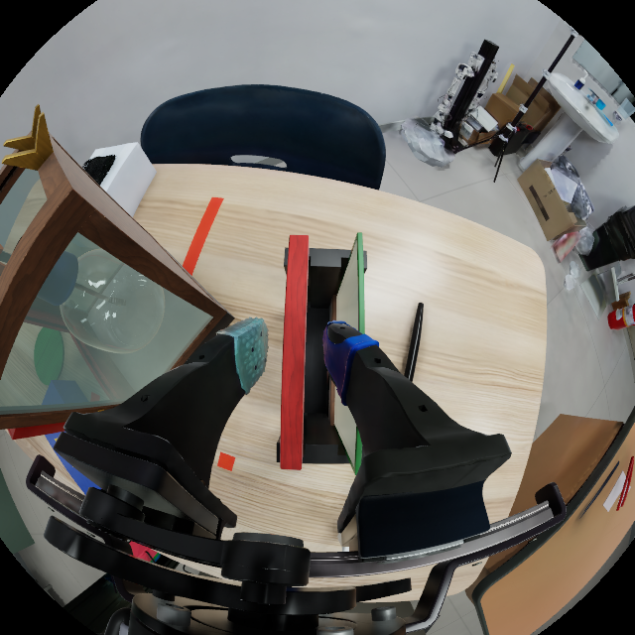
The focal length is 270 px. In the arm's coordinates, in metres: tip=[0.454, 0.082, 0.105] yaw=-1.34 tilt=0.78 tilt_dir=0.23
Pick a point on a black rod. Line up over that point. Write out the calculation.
Black rod: at (418, 326)
Spot straight below the gripper: (298, 326)
Error right in the image ≈ 0.130 m
Error up in the image ≈ 0.028 m
Image right, in the arm's axes = (cos(yaw), sin(yaw)) = (cos(-1.34), sin(-1.34)) = (0.229, -0.973)
Image up, in the arm's axes = (-sin(yaw), cos(yaw)) = (0.973, 0.229)
Move = error right * image right + error up * image up = 0.130 * (0.229, -0.973) + 0.028 * (0.973, 0.229) = (0.057, -0.120) m
New position = tip + move = (0.454, 0.082) + (0.057, -0.120) = (0.511, -0.038) m
Distance to move = sqrt(0.057^2 + (-0.120)^2) = 0.133 m
Lined up before the move (within 0.02 m)? 0.133 >= 0.02, so no
